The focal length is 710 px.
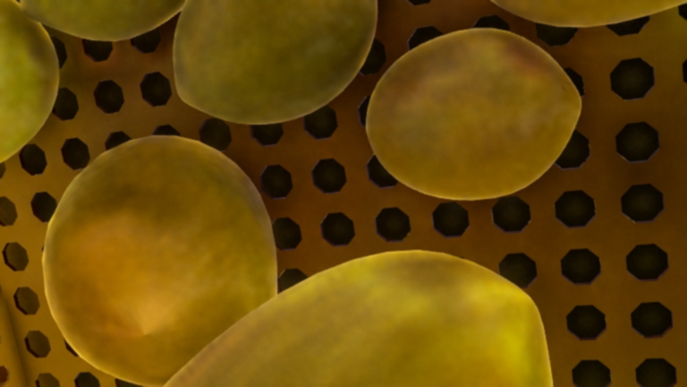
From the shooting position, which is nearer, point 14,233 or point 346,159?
point 346,159

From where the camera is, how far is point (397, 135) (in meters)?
0.19

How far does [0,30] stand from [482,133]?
0.15 meters

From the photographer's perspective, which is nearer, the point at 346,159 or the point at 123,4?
the point at 123,4

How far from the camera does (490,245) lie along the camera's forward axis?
0.752 ft

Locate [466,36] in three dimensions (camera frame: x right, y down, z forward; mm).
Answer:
(32, -41, 185)

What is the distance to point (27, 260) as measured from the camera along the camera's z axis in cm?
29.7

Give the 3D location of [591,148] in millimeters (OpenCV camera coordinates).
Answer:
(75, -14, 214)

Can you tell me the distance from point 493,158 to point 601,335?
0.09 m

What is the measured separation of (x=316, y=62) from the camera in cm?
18.7

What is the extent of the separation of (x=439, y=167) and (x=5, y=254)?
19.4cm

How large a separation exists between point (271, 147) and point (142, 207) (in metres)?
0.07

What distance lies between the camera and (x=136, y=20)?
0.690 ft

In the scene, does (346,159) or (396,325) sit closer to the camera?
(396,325)

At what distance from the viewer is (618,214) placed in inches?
8.51

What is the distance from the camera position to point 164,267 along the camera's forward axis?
0.589 feet

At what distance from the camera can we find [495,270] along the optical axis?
231 mm
